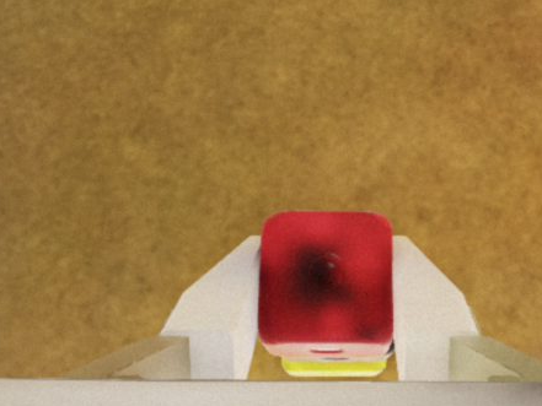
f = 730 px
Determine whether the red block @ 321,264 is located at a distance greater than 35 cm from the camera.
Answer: No
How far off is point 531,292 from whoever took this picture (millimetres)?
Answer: Approximately 280 mm
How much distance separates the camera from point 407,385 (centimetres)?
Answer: Approximately 10.2 cm
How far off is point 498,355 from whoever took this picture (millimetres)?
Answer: Approximately 126 mm
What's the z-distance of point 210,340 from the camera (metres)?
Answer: Approximately 0.140 m
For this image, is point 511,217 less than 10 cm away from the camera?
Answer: No
